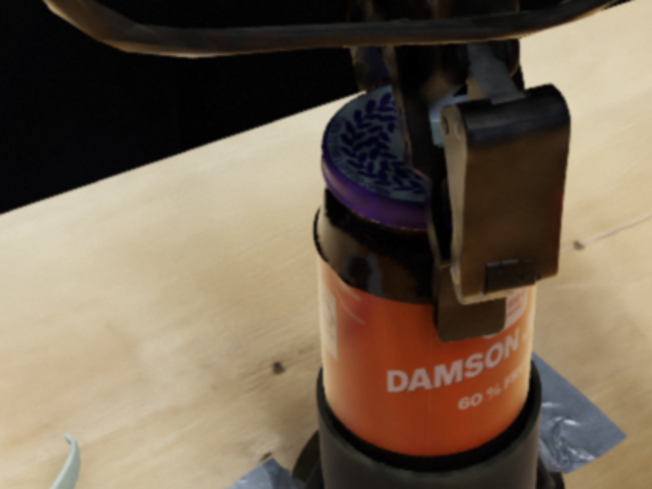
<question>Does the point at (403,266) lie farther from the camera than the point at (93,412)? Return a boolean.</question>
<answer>false</answer>
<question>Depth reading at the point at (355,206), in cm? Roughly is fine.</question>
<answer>40 centimetres</answer>
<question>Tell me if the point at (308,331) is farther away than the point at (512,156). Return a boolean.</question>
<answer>true</answer>
